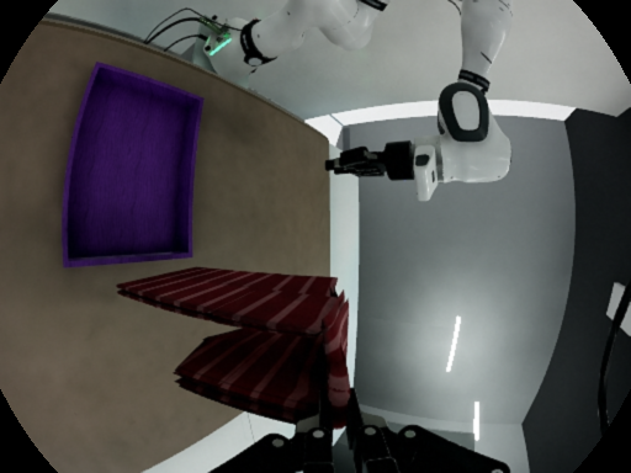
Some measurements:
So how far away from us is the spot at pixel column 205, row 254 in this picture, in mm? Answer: 429 mm.
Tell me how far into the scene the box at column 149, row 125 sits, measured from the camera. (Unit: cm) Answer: 30.4 cm.
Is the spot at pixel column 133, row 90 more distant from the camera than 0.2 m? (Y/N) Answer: Y.
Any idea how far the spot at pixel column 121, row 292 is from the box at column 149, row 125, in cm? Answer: 27.7 cm.
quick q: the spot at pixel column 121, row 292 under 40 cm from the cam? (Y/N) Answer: Y.
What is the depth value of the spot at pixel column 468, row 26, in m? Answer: 0.263 m.
